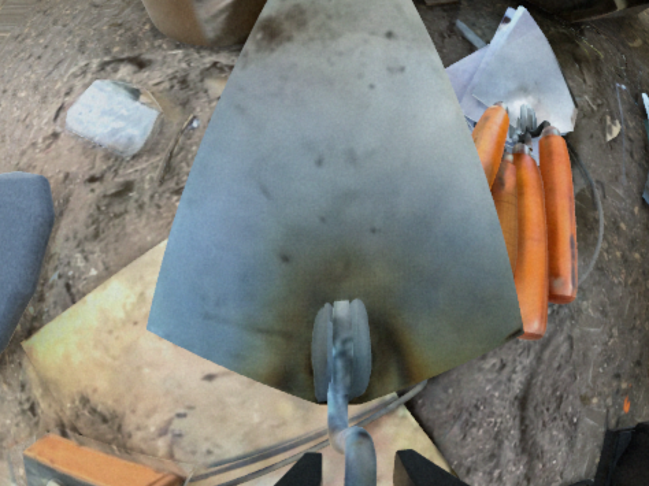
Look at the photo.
As seen in the photo, which lies farther from the camera: pixel (x=193, y=130) or the steel trowel at pixel (x=326, y=107)?
Answer:
pixel (x=193, y=130)
As seen in the photo, which lies farther from the camera: pixel (x=579, y=34) or pixel (x=342, y=426)?
Answer:
pixel (x=579, y=34)
As seen in the photo, which lies farther from the camera: pixel (x=100, y=123) or pixel (x=130, y=364)?
Answer:
pixel (x=100, y=123)
As seen in the photo, which lies farther from the camera: pixel (x=614, y=115) or pixel (x=368, y=404)?
Answer:
pixel (x=614, y=115)
Estimate the distance that separates pixel (x=368, y=404) and the steel trowel at pixel (x=326, y=107). Answer in inches.
Answer:
9.1
How far does pixel (x=579, y=34) sit from pixel (x=193, y=130), in inches?
Answer:
20.9
